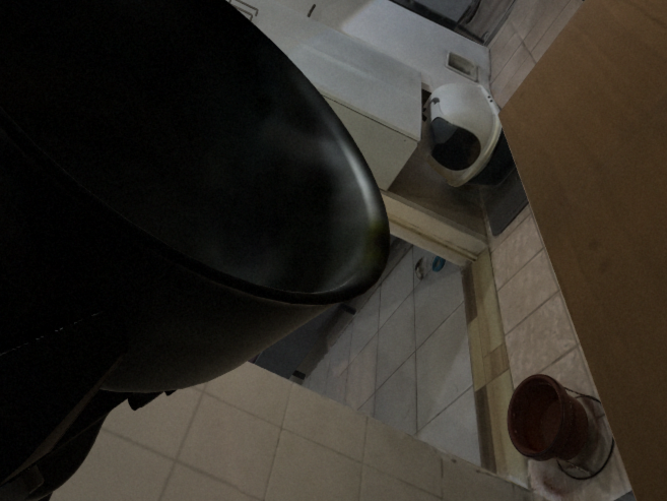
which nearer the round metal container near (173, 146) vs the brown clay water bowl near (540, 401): The round metal container.
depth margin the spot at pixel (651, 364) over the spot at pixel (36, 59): 0.117 m.
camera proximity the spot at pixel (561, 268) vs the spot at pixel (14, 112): The spot at pixel (14, 112).
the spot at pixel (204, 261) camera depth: 0.159 m.
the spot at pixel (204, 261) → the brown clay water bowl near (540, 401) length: 1.318 m.
